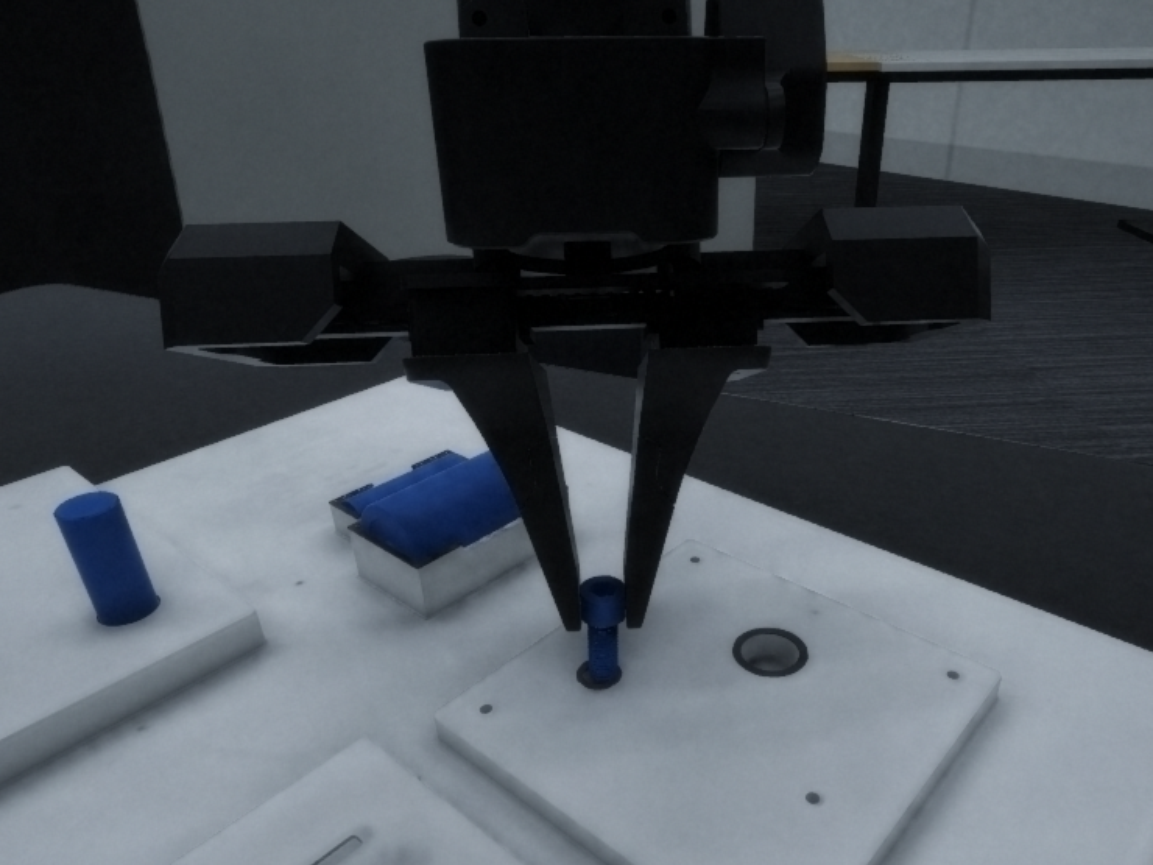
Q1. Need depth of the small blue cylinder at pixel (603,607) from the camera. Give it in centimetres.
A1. roughly 21.9 cm

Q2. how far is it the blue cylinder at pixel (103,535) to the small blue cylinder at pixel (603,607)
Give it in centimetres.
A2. roughly 14.3 cm

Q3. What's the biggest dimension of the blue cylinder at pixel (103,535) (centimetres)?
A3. roughly 4.0 cm

